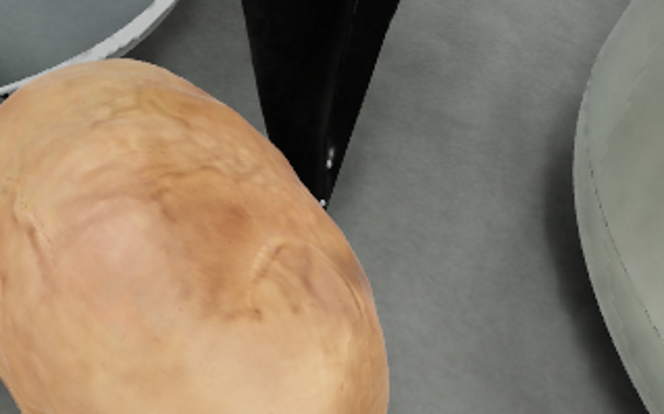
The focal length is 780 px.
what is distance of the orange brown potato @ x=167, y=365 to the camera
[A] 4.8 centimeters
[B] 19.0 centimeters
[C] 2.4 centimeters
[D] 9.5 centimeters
[D] 9.5 centimeters
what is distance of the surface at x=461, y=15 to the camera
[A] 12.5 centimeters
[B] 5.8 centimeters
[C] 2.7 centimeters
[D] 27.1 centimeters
[D] 27.1 centimeters
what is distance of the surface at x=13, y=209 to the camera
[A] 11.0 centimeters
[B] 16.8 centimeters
[A] 11.0 centimeters
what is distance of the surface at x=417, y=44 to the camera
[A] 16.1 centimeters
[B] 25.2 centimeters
[B] 25.2 centimeters
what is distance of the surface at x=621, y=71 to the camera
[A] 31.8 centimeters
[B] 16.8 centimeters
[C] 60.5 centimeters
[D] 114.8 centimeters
[B] 16.8 centimeters
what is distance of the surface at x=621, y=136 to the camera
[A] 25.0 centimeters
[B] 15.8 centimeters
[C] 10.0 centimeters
[B] 15.8 centimeters
